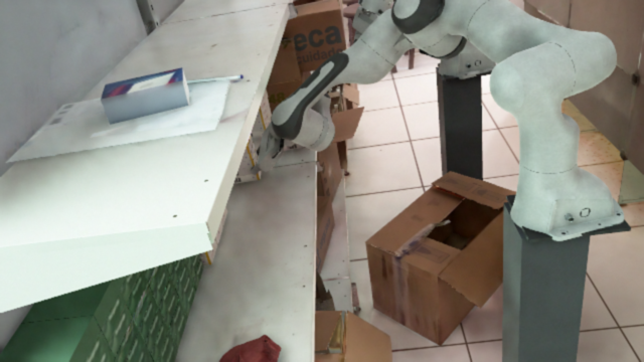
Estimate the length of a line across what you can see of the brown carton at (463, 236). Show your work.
Actual span ~ 60.7 cm
Opposite edges: (382, 312), (513, 191)
Apparent span = sqrt((513 - 382)**2 + (312 - 191)**2) = 178 px
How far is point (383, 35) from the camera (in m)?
1.264
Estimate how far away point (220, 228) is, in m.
1.329
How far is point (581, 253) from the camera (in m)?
1.149
